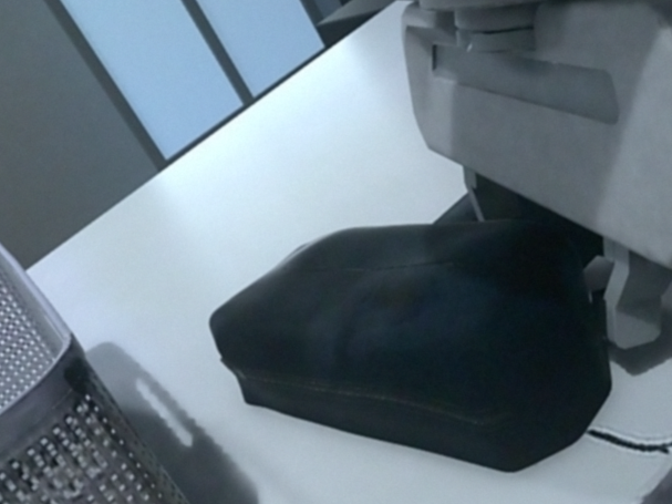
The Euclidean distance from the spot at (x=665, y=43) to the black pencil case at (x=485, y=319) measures one hundred six millimetres.
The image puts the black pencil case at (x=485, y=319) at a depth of two hundred seventy-two millimetres.
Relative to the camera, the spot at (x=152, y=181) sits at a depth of nine hundred sixty-one millimetres.
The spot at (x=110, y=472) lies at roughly two hundred fifty-four millimetres from the camera.
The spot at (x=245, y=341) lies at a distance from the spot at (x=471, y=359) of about one hundred thirty-seven millimetres.
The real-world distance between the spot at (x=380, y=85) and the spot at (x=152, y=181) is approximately three hundred thirty-two millimetres.
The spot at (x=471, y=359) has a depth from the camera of two hundred sixty-seven millimetres.
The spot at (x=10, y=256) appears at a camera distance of three hundred eighty-seven millimetres.
